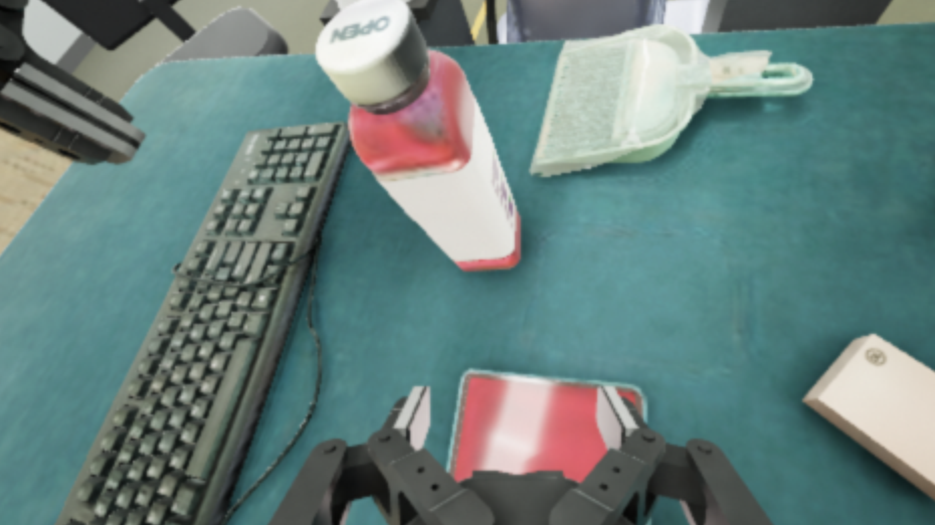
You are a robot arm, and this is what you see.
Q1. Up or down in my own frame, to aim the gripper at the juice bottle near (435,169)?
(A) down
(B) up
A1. (B) up

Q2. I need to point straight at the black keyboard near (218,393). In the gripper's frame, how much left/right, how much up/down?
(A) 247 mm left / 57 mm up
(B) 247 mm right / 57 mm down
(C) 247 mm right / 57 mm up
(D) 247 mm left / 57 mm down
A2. (D) 247 mm left / 57 mm down

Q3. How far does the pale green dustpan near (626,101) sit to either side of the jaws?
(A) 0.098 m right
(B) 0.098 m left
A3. (A) 0.098 m right

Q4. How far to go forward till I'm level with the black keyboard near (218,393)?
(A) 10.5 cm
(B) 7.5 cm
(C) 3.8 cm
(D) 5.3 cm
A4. (A) 10.5 cm

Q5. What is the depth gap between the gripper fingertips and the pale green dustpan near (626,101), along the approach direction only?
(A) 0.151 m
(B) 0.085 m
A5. (A) 0.151 m

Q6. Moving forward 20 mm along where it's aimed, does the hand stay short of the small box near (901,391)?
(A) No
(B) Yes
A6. (A) No

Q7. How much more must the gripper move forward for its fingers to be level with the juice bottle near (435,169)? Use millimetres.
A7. 15 mm

